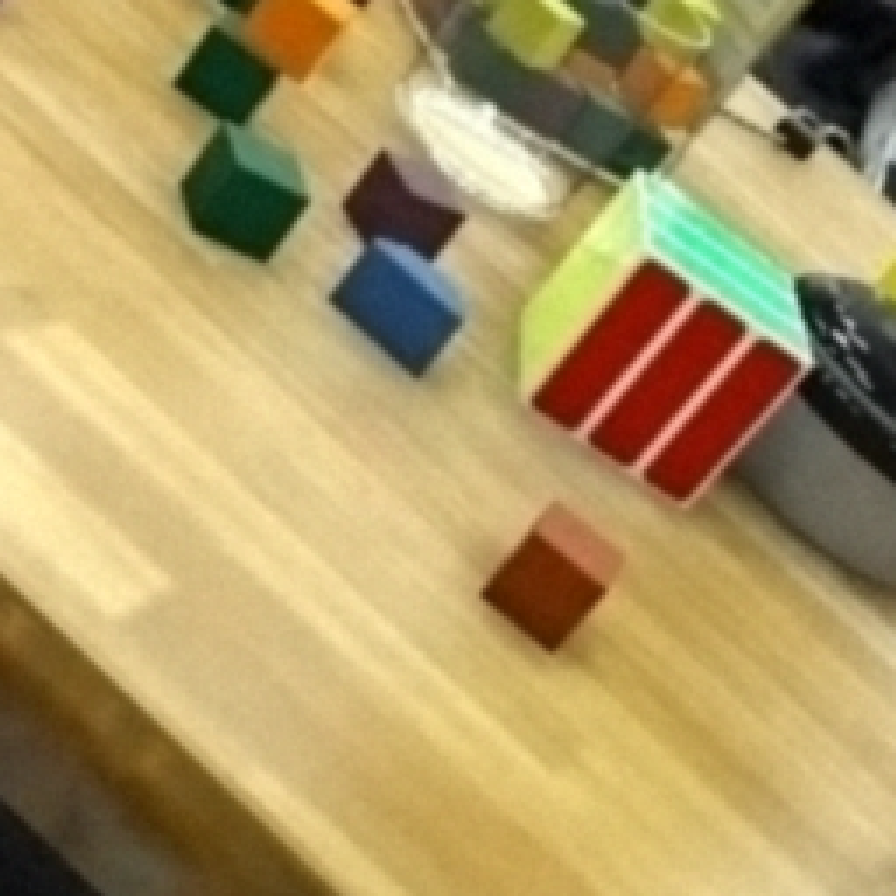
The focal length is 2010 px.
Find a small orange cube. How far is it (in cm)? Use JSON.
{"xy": [295, 12], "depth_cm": 64.4}
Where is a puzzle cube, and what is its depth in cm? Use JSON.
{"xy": [645, 281], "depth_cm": 62.9}
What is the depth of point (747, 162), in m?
1.09
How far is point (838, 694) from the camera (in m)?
0.65
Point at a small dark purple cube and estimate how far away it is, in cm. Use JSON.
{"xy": [418, 194], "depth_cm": 65.3}
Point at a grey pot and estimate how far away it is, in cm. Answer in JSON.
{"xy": [824, 474], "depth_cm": 70.9}
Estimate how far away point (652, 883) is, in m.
0.49
